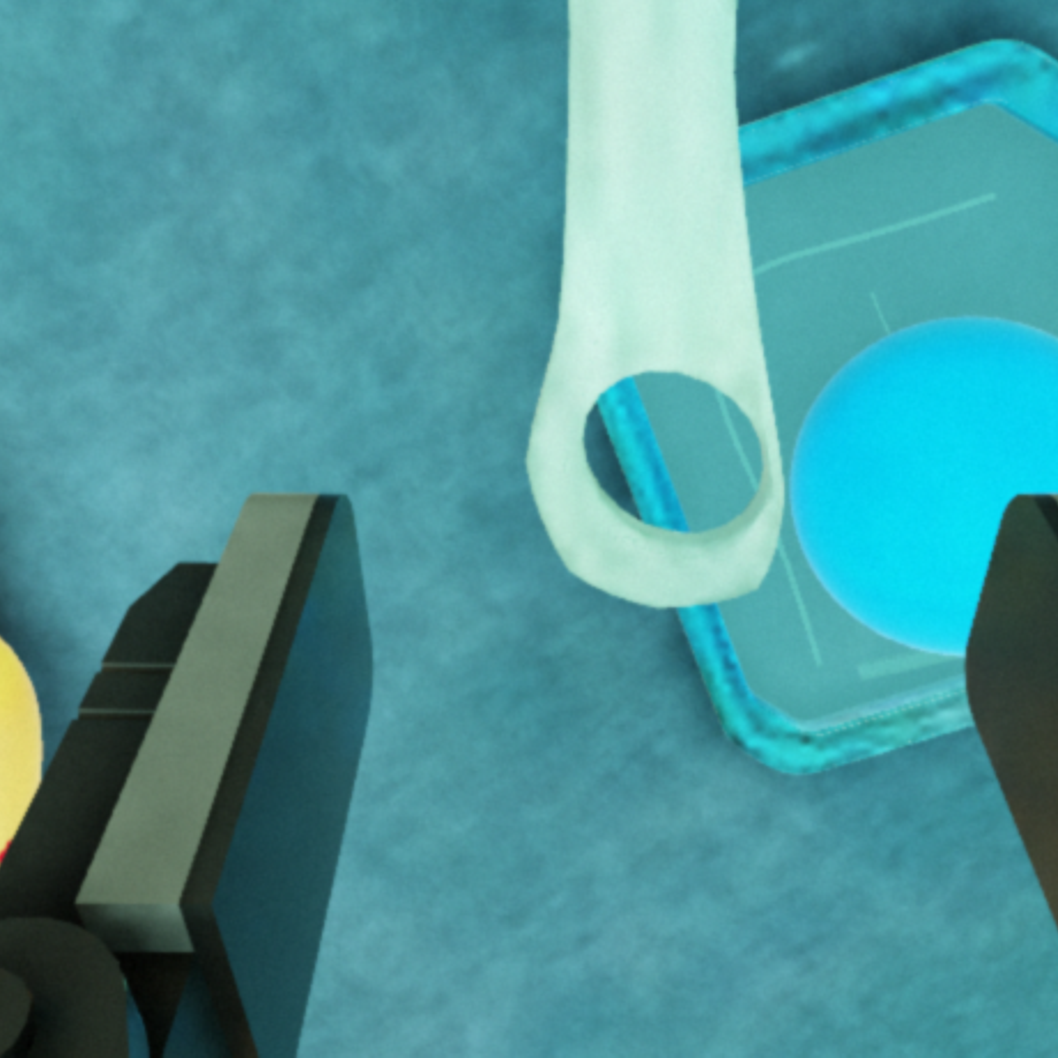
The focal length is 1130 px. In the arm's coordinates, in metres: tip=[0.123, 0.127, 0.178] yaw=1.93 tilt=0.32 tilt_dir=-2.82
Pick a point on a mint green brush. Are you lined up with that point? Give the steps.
Mint green brush: pixel (624, 297)
Going straight down, the gripper lands at: (604, 324)
Error right in the picture ~ -0.003 m
Error up in the picture ~ 0.021 m
Picture right, in the arm's axes = (cos(yaw), sin(yaw)) = (cos(1.93), sin(1.93)) = (-0.352, 0.936)
Picture up, in the arm's axes = (-sin(yaw), cos(yaw)) = (-0.936, -0.352)
Move = error right * picture right + error up * picture up = -0.003 * (-0.352, 0.936) + 0.021 * (-0.936, -0.352) = (-0.019, -0.010) m
Target = tip + move = (0.123, 0.127) + (-0.019, -0.010) = (0.104, 0.117) m
Length of the move = sqrt((-0.019)**2 + (-0.010)**2) = 0.021 m
Lined up (within 0.02 m)? 0.021 >= 0.02, so no
